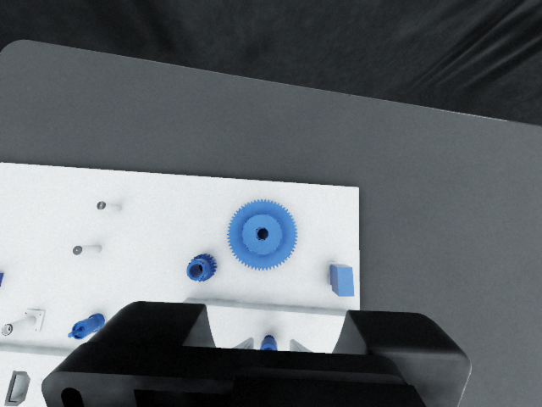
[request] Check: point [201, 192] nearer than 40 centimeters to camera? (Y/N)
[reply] Y
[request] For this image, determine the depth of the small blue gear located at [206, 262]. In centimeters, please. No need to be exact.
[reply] 16 centimeters
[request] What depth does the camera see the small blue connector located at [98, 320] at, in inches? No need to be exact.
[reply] 6 inches
